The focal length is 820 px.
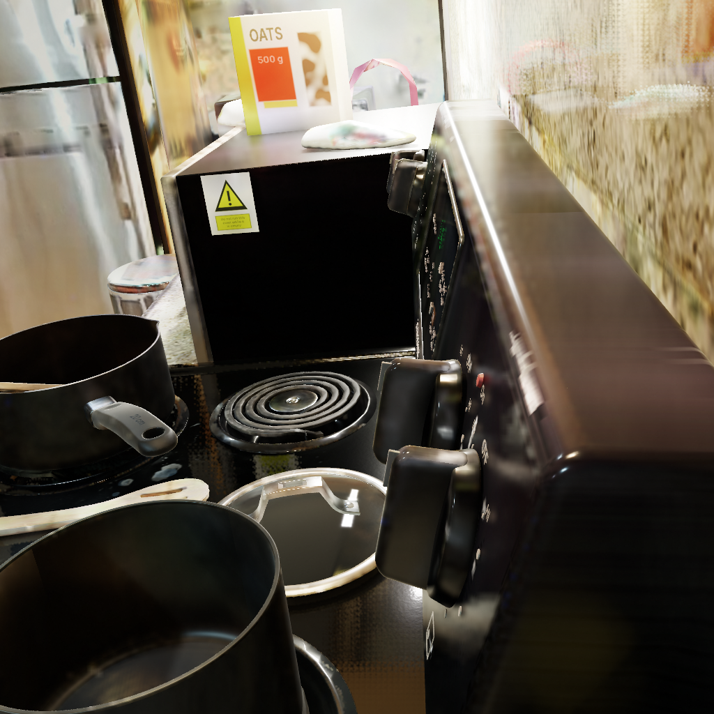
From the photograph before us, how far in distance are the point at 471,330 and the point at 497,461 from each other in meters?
0.11

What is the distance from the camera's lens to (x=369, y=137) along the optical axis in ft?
3.32

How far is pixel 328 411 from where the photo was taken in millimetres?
857

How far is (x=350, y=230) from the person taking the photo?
3.330 ft

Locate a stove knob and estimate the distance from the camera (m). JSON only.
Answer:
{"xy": [418, 484], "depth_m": 0.288}

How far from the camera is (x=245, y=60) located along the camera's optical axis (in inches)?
47.53

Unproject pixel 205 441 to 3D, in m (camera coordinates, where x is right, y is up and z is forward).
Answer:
(-0.158, -0.088, 0.854)

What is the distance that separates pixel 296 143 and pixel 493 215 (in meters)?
0.75

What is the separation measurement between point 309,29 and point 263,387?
56.7cm

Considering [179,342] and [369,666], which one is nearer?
[369,666]

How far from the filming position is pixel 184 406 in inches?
36.74

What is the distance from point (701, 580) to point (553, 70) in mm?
459

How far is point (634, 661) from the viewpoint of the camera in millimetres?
223

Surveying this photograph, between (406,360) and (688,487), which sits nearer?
(688,487)

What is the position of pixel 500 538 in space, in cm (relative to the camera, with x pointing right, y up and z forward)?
(4.2, -5.3, 24.0)

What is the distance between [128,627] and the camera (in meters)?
0.56

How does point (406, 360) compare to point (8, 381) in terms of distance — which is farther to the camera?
point (8, 381)

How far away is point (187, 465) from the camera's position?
813 mm
